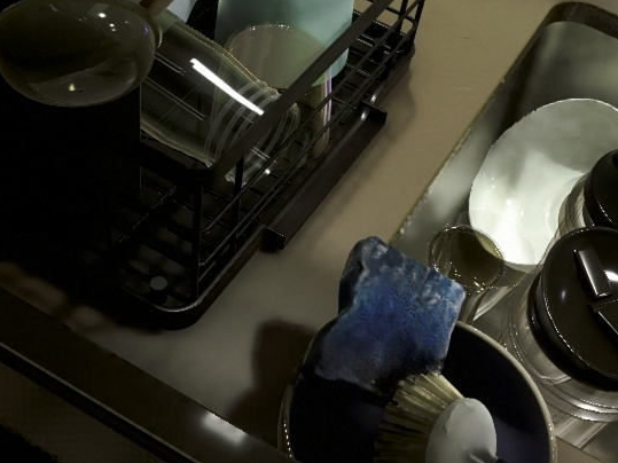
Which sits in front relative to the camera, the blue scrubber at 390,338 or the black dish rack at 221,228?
blue scrubber
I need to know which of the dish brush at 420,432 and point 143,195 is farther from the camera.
point 143,195
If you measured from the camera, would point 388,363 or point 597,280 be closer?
point 388,363
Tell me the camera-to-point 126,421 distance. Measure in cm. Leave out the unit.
32.5
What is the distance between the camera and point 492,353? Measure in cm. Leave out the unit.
44.3
